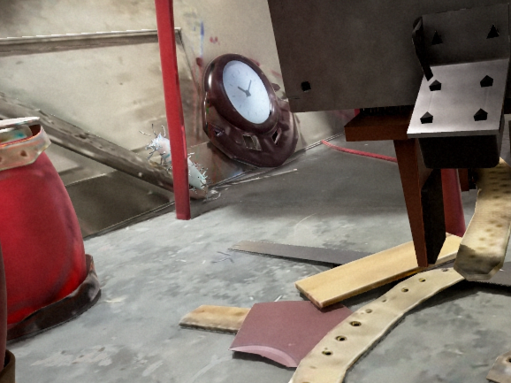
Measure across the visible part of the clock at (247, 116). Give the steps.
True size: about 29.2 cm
Endpoints: (202, 73), (289, 156)
Size in the image = sqrt((289 - 202)^2 + (156 - 73)^2) = 120 px
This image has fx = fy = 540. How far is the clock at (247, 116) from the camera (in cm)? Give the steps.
Distance = focal length * true size / size in the image = 540 * 29.2 / 120 = 131.4 cm
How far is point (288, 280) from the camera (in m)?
0.644
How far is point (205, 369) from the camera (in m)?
0.482
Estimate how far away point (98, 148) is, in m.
0.907
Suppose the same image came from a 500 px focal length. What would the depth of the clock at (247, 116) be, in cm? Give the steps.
Distance = focal length * true size / size in the image = 500 * 29.2 / 120 = 121.7 cm
